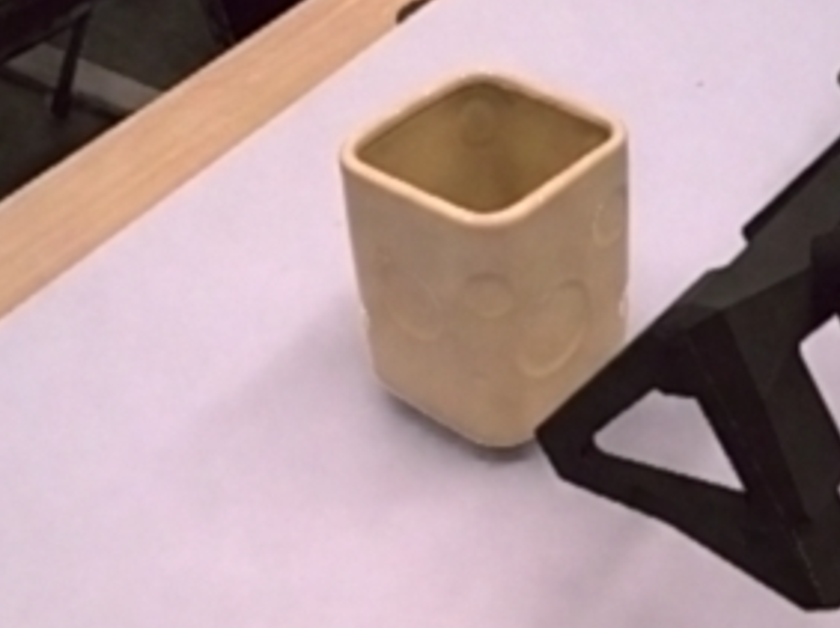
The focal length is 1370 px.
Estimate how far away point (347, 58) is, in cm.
80.9
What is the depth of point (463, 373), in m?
0.486
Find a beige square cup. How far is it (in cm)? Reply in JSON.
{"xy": [537, 263], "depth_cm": 45.9}
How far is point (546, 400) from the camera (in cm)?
50.0
